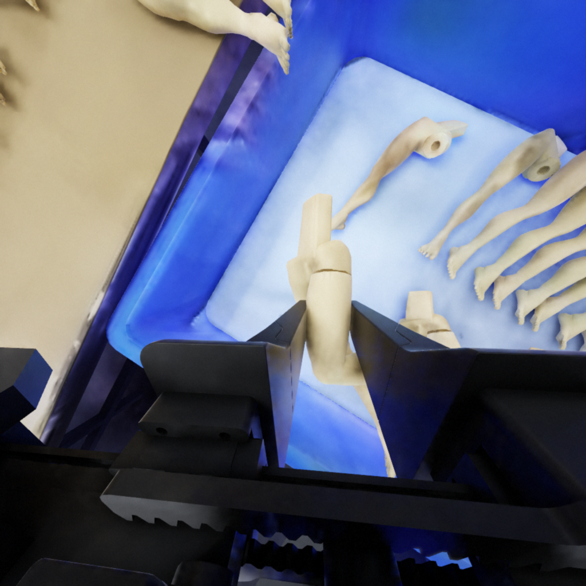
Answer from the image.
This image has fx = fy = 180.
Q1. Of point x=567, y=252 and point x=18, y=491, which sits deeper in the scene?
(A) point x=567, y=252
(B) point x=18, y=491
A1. (A)

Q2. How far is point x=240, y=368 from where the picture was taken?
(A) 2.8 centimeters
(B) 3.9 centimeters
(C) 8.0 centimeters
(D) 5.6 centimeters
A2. (B)

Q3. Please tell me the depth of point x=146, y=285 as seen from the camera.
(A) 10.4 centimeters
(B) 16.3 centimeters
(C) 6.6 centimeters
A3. (B)

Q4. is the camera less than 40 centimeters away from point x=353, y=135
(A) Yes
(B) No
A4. (A)

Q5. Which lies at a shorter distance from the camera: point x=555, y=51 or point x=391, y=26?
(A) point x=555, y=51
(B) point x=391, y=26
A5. (A)

